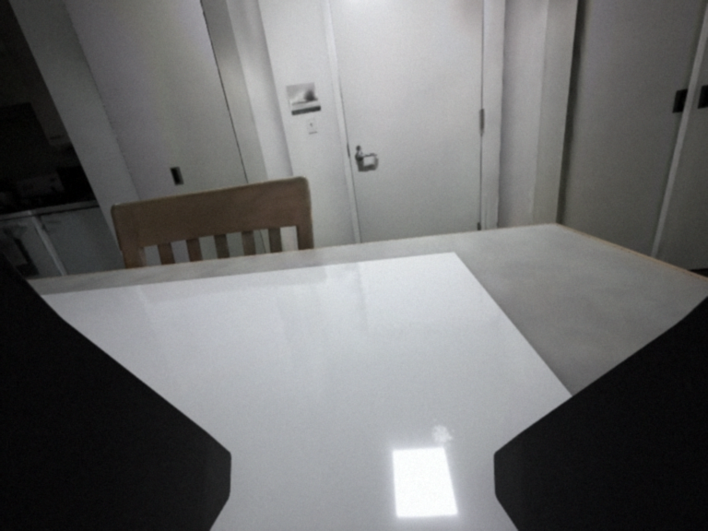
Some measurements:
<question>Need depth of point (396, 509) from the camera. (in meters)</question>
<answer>0.110 meters.</answer>
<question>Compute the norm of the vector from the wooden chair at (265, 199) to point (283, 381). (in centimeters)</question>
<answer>48.2 centimeters.</answer>
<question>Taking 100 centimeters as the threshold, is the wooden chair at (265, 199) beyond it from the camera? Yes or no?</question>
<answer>No.</answer>
